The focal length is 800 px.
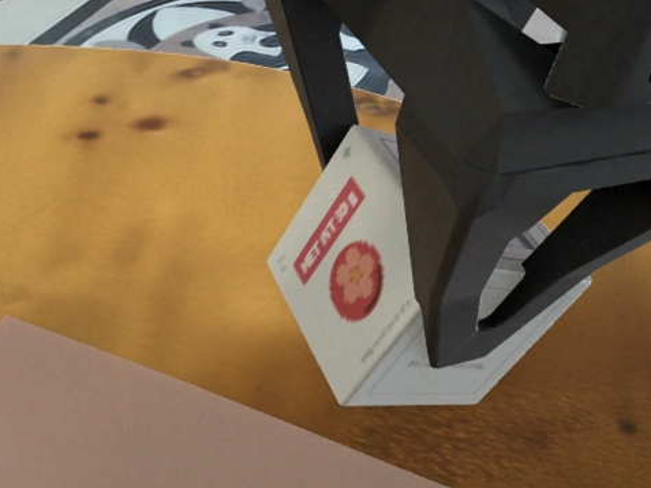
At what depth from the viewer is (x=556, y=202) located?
0.11 meters

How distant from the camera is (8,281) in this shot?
10.56 inches

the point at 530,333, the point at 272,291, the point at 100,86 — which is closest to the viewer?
the point at 530,333

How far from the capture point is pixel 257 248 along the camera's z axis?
0.28 m

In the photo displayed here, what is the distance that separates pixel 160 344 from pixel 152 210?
0.07 metres

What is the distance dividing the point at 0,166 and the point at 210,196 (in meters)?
0.09

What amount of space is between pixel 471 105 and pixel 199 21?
5.974 ft

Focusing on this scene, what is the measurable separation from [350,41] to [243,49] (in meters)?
0.23

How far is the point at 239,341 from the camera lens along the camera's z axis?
0.25 m

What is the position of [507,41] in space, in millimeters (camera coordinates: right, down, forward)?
(23, -25, 104)

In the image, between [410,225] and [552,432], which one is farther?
[552,432]

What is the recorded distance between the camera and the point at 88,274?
0.891 feet

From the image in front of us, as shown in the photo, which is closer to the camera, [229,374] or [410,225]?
[410,225]

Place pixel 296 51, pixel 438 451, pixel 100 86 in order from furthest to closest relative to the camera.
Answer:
pixel 100 86 > pixel 438 451 > pixel 296 51

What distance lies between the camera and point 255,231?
0.29m

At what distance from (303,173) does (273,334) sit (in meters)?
0.09

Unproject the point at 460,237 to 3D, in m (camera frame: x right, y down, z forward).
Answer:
(0.019, -0.001, 0.115)

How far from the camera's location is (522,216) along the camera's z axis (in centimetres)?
11.3

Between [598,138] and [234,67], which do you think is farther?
[234,67]

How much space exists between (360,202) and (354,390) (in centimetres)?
3.9

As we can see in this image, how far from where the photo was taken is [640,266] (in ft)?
0.91

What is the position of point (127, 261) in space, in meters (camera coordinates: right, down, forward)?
(-0.070, 0.006, 0.278)

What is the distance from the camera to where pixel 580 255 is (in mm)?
154
